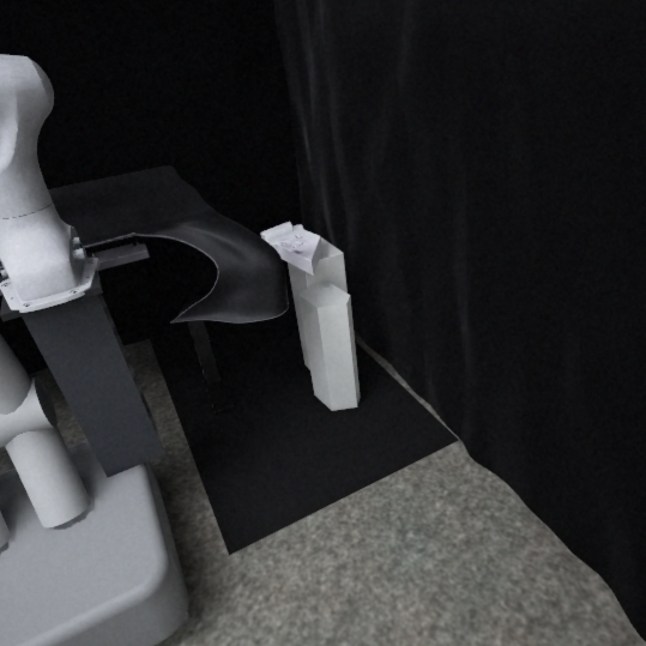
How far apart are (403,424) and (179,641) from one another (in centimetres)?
84.8

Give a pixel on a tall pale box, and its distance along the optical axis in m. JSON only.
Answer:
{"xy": [327, 352], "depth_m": 1.551}

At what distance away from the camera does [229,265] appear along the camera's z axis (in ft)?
4.144

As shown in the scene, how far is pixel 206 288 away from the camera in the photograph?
129.0 cm

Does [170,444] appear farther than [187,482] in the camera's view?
Yes

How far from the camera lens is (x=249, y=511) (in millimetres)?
1374

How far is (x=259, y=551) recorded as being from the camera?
126.8 cm

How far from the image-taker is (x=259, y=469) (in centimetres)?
150.0

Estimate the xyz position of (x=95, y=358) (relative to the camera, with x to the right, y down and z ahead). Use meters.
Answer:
(-0.488, 0.078, 1.074)

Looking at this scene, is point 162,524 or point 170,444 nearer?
point 162,524

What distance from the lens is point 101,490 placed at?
1.188 m

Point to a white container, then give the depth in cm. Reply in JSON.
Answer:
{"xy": [289, 248], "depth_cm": 153.1}

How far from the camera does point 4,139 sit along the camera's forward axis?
866mm

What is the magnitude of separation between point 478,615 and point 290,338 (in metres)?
1.268

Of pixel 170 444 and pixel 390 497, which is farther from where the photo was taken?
pixel 170 444

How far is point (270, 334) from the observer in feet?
6.991

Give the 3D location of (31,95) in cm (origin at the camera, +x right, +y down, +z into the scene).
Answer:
(-49.4, -38.6, 86.5)

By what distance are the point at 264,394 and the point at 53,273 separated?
990 mm

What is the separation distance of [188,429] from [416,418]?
30.23 inches
